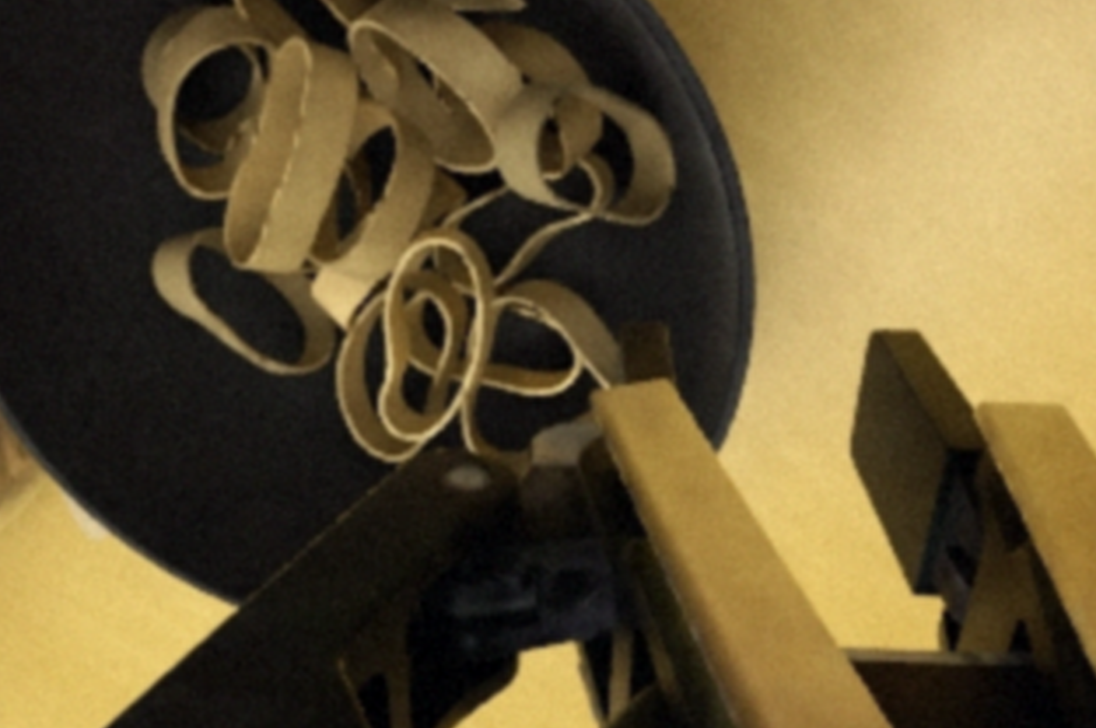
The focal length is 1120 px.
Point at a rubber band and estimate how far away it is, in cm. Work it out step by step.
Position in the image: (397, 351)
Edge pixels: (432, 433), (446, 228)
Size in pixels = √((446 - 432)² + (433 - 228)²) = 205 px
Physical size ≈ 5.0 cm
Depth = focal length · physical size / size in pixels = 1120 · 5.0 / 205 = 27.3 cm
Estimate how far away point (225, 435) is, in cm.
29.5
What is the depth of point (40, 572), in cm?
37.2
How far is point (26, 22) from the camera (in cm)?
22.7
